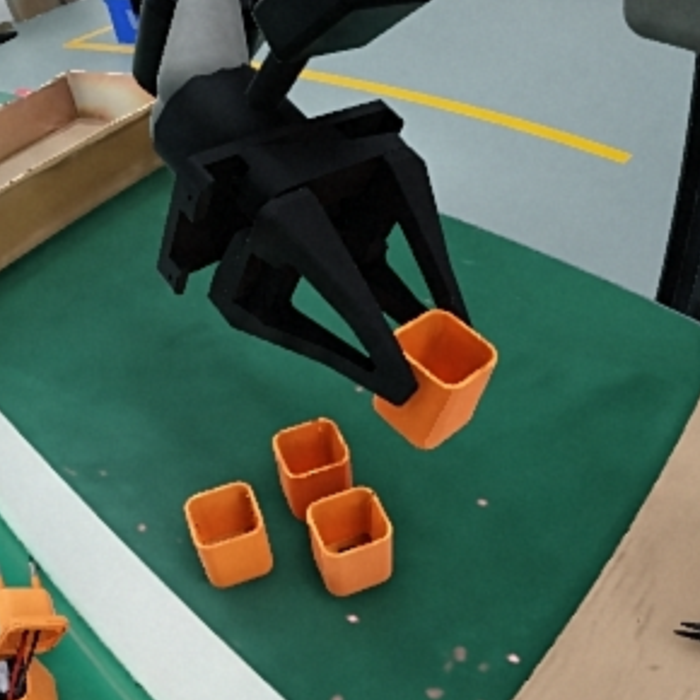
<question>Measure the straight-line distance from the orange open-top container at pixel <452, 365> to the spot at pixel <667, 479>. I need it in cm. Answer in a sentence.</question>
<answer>The direct distance between the orange open-top container at pixel <452, 365> and the spot at pixel <667, 479> works out to 15.8 cm.</answer>
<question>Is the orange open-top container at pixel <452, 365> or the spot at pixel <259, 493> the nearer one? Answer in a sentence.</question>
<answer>From the camera's viewpoint, the closer of the orange open-top container at pixel <452, 365> and the spot at pixel <259, 493> is the orange open-top container at pixel <452, 365>.</answer>
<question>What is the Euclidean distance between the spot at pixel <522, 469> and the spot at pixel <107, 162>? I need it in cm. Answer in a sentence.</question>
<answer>The 3D distance between the spot at pixel <522, 469> and the spot at pixel <107, 162> comes to 47.0 cm.</answer>
